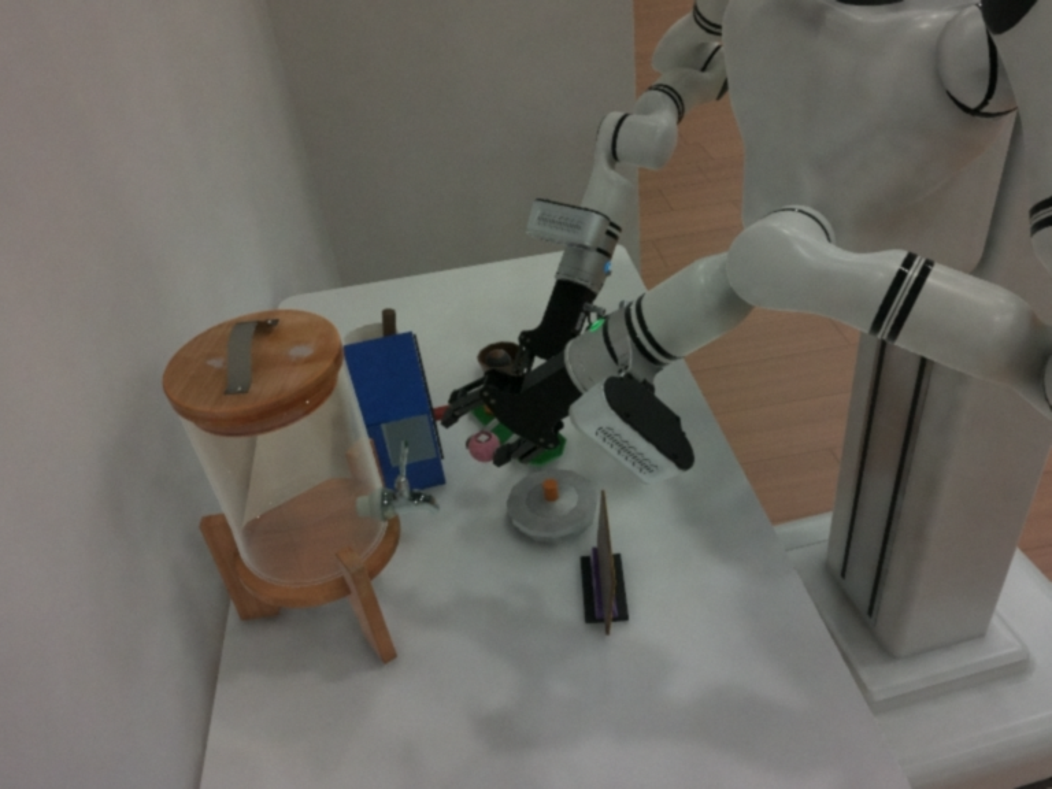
- far object the brown wooden dispenser stand vs the lid at (x=552, y=502): the lid
- nearest to cam (the clear water dispenser jar|the holder at (x=591, y=575)): the clear water dispenser jar
- the brown wooden dispenser stand at (x=352, y=584) to the clear water dispenser jar at (x=288, y=514) straight line: 9.1 centimeters
